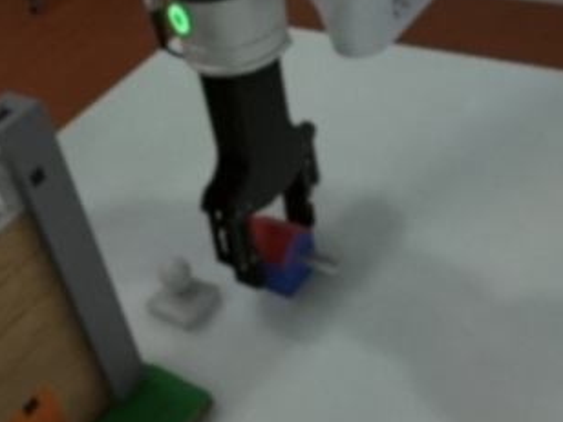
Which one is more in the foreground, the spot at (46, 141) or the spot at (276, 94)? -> Between the spot at (276, 94) and the spot at (46, 141), the nearer to the camera turns out to be the spot at (46, 141).
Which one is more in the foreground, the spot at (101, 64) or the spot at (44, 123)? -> Between the spot at (44, 123) and the spot at (101, 64), the nearer to the camera turns out to be the spot at (44, 123).
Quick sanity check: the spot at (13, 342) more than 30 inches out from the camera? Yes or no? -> No.
